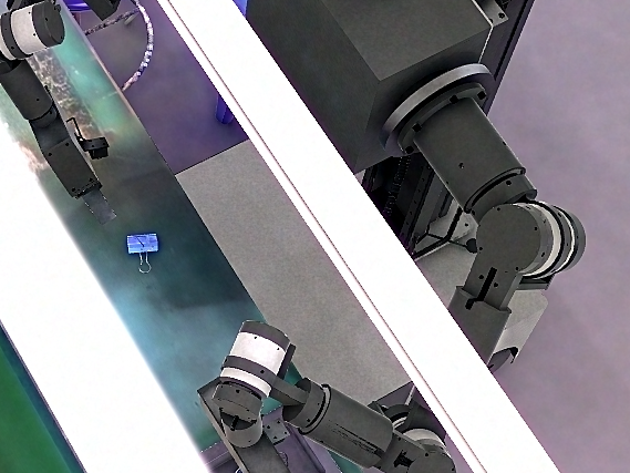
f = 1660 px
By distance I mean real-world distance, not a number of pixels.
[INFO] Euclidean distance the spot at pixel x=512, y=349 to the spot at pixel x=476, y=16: 1.2 meters
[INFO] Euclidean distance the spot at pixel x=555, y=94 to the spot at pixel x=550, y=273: 1.5 meters
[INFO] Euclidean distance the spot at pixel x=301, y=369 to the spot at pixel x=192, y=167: 0.4 meters
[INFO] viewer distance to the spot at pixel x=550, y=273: 2.0 meters
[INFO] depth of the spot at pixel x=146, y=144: 2.5 meters
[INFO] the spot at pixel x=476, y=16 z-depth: 2.1 meters
